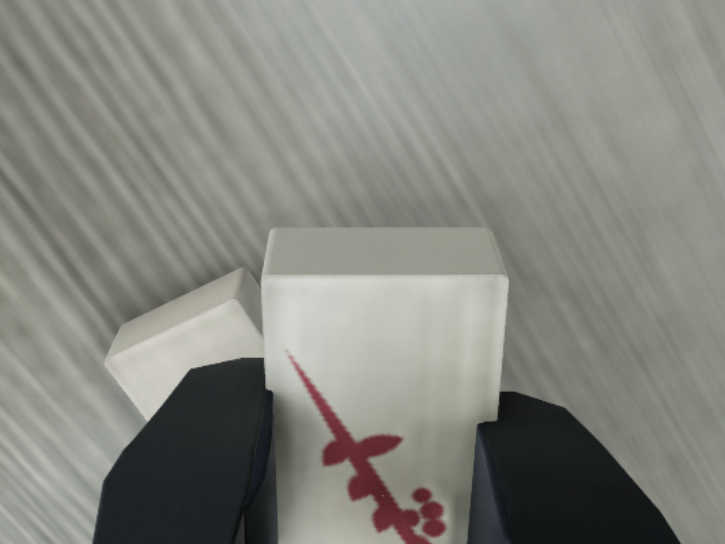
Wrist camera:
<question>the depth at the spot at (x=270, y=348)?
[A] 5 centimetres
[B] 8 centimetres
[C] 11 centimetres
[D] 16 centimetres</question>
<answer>C</answer>
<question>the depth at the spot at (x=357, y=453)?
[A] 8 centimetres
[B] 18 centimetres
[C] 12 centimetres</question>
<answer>C</answer>
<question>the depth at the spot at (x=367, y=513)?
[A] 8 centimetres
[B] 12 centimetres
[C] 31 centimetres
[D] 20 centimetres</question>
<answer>B</answer>
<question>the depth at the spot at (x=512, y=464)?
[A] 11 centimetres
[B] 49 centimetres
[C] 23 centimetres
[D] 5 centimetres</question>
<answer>A</answer>
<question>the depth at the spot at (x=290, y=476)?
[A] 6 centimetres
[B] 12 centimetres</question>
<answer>B</answer>
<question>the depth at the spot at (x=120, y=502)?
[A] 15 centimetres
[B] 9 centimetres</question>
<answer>B</answer>
